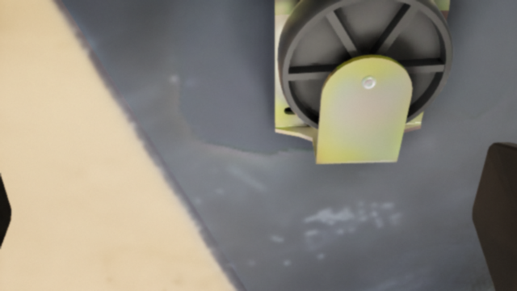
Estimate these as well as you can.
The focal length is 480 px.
What's the end-effector-frame vertical offset between the gripper's line and the surface at [370, 262] in inches?
Answer:
Down 3.8 in.
how far do I still have to push forward to be even with the surface at [102, 4]
(in inches)
Answer:
3.7 in.
To get the tool pointing straight at the surface at [102, 4], which way do I go and by how much in inches?
Answer:
Left 1.9 in / up 0.2 in.
Quick check: fingertips to the surface at [370, 262], along the approach axis, how far in inches?
Answer:
3.3 in.
Could you tell me how far to the left or right the surface at [370, 262] is from the fingers in inches?
Answer:
Right 1.9 in.
does the tool need to go right to center on the surface at [115, 42]
Write 1 for yes and 0 for no.
Answer:
0
How deep is the surface at [115, 42] relative to the fingertips, in the gripper's pointing direction in inches?
Answer:
3.7 in.
